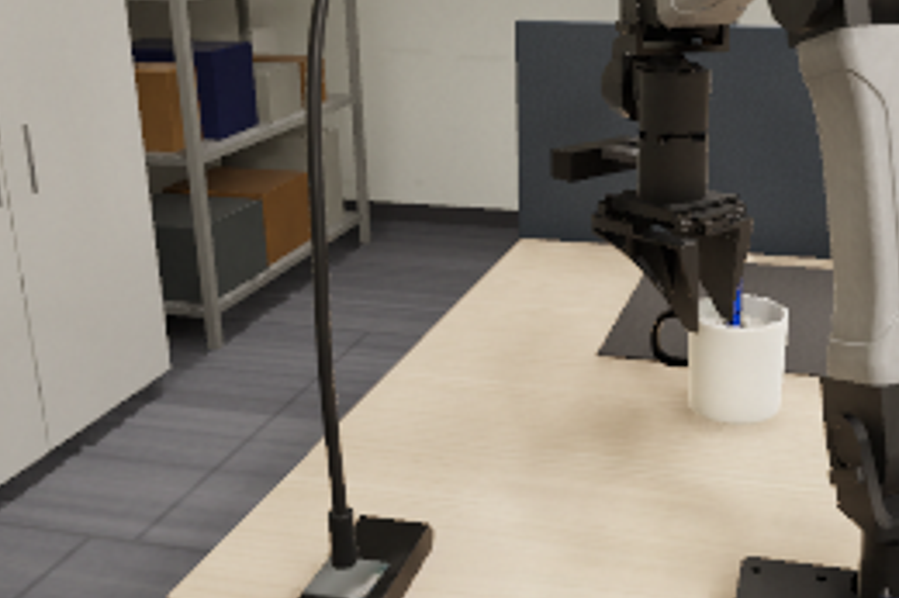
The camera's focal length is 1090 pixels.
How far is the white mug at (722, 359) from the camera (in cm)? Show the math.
Actual size ≈ 11.6 cm
Edges: (654, 359), (784, 359)
Apparent size = 784 - 654 = 130 px
Distance = focal length × actual size / apparent size = 1090 × 11.6 / 130 = 97.3 cm
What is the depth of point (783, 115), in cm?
130.2
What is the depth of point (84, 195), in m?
2.376
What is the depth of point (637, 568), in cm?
71.8
